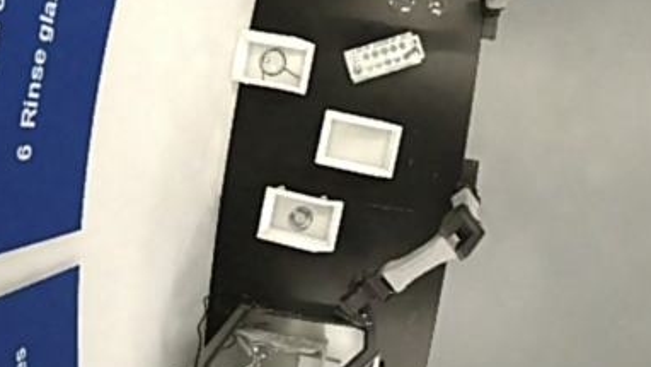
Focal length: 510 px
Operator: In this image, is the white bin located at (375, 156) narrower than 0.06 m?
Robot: no
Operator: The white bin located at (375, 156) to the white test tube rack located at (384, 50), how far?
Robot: 0.33 m
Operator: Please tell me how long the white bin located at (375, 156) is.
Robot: 0.23 m
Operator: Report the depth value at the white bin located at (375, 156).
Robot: 1.55 m
